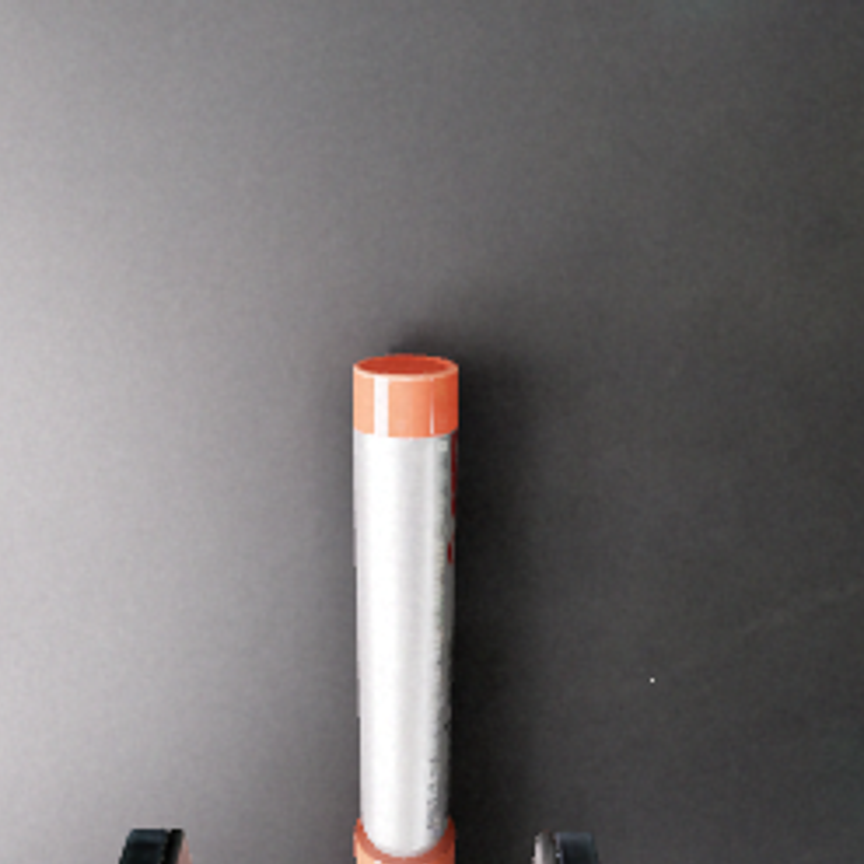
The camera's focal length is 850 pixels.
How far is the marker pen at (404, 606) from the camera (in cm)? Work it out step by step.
True span ≈ 1.6 cm
Edges: (356, 606), (453, 606)
Span in pixels = 453 − 356 = 97 px
Distance from the camera = focal length × true span / span in pixels = 850 × 1.6 / 97 = 14.0 cm
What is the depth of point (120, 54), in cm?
12.3
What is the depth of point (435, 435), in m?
0.13
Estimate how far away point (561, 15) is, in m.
0.12
